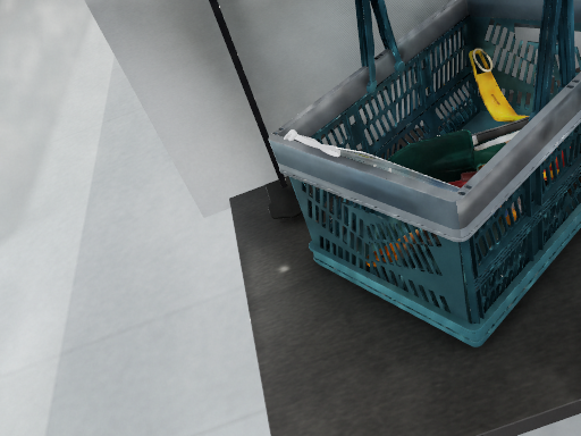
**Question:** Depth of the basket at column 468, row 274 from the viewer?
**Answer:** approx. 15.7 inches

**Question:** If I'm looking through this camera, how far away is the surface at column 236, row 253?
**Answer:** approx. 78.8 inches

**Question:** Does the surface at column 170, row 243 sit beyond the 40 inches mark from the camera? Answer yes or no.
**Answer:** yes

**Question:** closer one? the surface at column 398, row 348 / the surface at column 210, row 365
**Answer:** the surface at column 398, row 348

